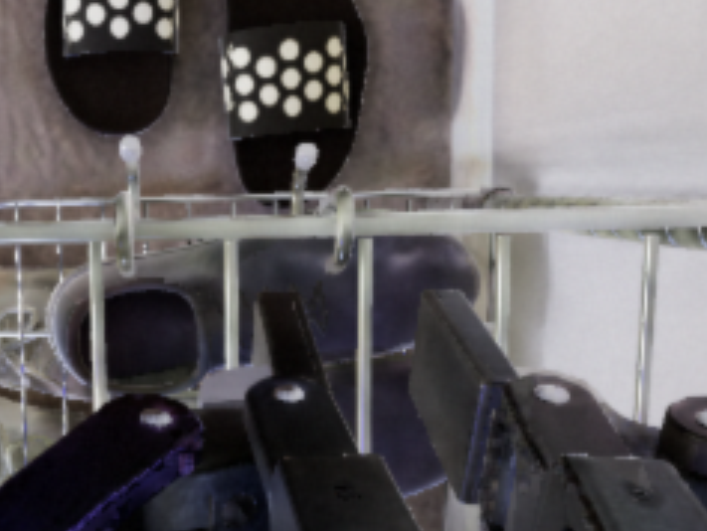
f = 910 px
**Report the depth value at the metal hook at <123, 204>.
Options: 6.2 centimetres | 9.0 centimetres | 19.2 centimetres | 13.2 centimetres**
19.2 centimetres

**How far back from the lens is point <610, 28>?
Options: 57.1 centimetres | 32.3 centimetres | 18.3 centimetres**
57.1 centimetres

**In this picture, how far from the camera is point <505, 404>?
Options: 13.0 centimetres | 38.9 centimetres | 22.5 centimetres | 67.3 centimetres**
13.0 centimetres

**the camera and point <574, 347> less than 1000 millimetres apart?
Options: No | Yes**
Yes

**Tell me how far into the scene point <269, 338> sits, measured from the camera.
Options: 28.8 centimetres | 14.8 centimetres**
14.8 centimetres

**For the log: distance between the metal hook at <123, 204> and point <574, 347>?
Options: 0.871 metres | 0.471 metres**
0.471 metres

